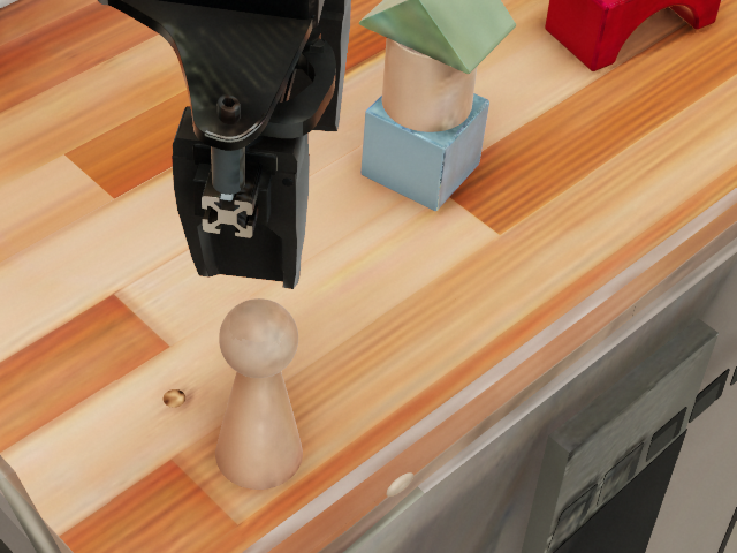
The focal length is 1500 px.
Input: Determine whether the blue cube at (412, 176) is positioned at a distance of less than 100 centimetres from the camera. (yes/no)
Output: yes
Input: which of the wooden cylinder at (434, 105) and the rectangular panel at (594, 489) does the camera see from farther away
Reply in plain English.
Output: Of the wooden cylinder at (434, 105) and the rectangular panel at (594, 489), the more distant from the viewpoint is the rectangular panel.
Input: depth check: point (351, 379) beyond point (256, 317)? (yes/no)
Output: yes
